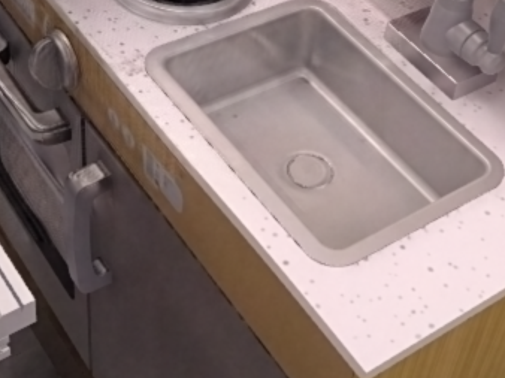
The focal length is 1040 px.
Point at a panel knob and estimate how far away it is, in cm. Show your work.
Position in the image: (48, 62)
Endpoints: (43, 37), (56, 90)
Size in pixels = √((56 − 43)² + (90 − 37)²) = 55 px
Real size ≈ 5.0 cm
Distance from the camera = focal length × real size / size in pixels = 1040 × 5.0 / 55 = 94.5 cm
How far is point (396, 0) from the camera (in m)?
0.95
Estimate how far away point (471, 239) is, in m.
0.74
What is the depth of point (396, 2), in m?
0.94
